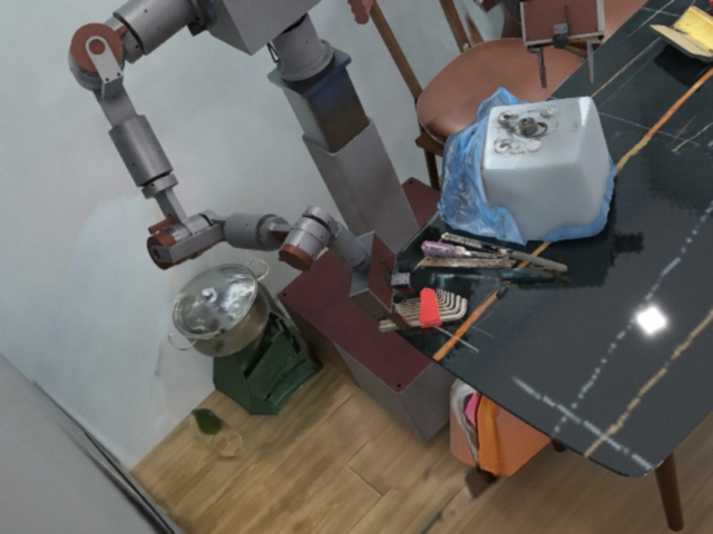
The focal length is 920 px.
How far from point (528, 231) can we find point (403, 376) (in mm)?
678

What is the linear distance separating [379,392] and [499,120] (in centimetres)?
97.3

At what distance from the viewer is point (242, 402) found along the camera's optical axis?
2.92m

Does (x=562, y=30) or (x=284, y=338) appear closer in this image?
(x=562, y=30)

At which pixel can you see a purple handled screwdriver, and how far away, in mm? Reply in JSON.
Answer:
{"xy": [428, 245], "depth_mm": 1958}

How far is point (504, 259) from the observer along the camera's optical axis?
1.88 meters

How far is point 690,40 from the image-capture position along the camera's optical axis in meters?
2.10

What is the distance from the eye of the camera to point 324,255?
280.7 centimetres

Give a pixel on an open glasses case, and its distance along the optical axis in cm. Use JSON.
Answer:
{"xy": [691, 31], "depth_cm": 214.1}

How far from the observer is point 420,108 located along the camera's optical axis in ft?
9.13

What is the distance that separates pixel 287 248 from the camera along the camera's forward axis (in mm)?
1625

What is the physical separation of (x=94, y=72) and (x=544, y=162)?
2.834 ft

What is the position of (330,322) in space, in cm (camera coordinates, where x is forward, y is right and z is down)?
(262.3, -7.5, 15.8)

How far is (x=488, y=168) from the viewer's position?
1797 mm

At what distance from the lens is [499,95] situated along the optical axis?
6.577ft

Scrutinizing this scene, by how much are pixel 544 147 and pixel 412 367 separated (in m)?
0.84

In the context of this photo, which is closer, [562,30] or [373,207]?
[562,30]

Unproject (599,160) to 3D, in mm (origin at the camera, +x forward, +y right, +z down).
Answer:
(1865, 495, -216)

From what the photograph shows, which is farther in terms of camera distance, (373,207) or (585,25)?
(373,207)
